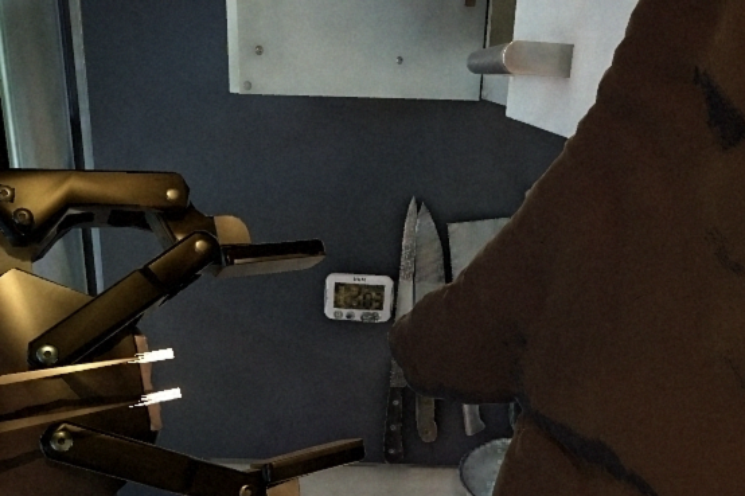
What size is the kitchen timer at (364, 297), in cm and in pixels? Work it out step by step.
Physical size ≈ 8.5 cm
Edge pixels: (324, 295), (392, 300)
Size in the image = √((392 - 324)² + (300 - 295)²) = 68 px
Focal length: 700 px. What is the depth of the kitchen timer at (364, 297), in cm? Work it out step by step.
Depth = focal length · physical size / size in the image = 700 · 8.5 / 68 = 87.5 cm
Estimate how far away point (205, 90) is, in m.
0.816
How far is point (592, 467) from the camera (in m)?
0.218
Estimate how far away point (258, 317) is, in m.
0.912
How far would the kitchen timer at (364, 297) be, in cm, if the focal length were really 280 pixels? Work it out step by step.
Depth = focal length · physical size / size in the image = 280 · 8.5 / 68 = 35.0 cm
